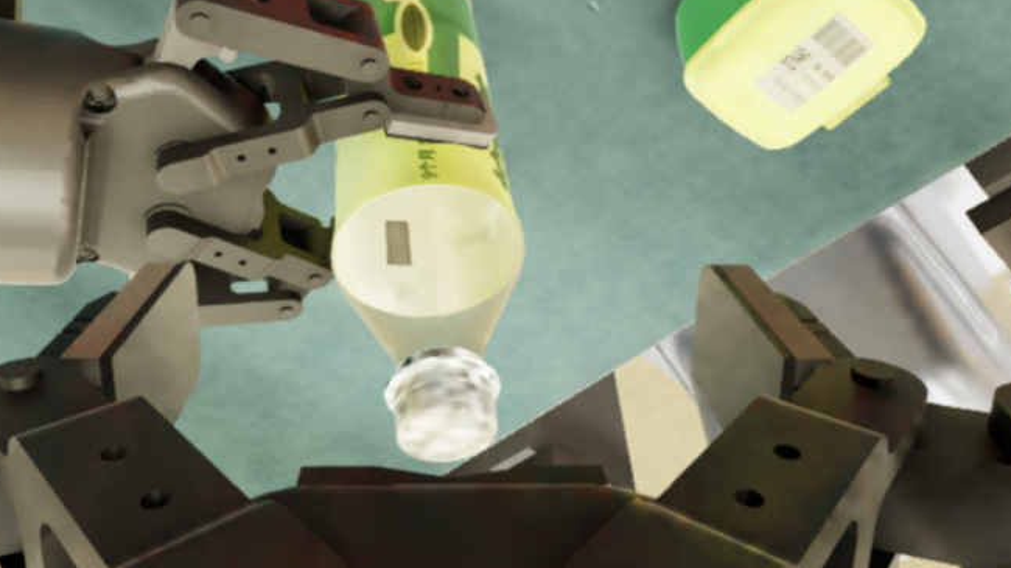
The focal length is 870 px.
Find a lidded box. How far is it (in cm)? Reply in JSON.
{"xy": [770, 31], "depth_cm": 36.5}
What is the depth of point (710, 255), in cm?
54.1
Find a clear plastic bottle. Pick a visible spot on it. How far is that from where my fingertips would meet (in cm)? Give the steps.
Where the fingertips would meet: pixel (448, 302), depth ≈ 15.5 cm
Clear plastic bottle: pixel (456, 224), depth ≈ 25.4 cm
Ahead = object depth - fingertip depth = 25.4 - 15.5 = 9.9 cm
Right of the fingertips ≈ 0.1 cm
Down from the fingertips ≈ -0.9 cm
Total distance = sqrt(ahead^2 + right^2 + down^2) = sqrt(9.9^2 + 0.1^2 + (-0.9)^2) = 9.9 cm
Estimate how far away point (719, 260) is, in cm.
54.4
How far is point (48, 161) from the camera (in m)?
0.222
